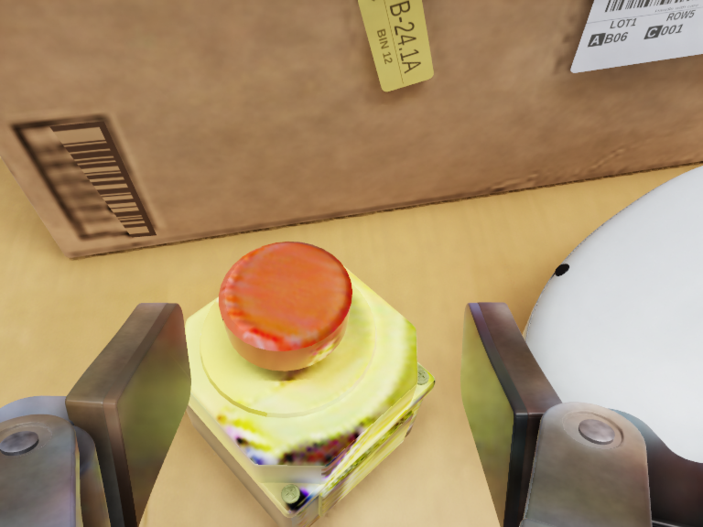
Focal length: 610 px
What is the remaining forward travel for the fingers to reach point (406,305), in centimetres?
15.8 centimetres

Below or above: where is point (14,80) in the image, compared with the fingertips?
Above

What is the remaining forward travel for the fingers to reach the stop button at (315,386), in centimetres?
5.6 centimetres

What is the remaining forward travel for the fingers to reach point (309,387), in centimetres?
5.6 centimetres

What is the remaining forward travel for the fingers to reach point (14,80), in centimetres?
12.5 centimetres

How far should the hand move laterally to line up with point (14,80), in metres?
Left 0.119 metres

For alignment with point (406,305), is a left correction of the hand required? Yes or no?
No

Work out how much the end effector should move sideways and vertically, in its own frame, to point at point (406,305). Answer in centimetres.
Right 3.2 centimetres, then down 7.1 centimetres

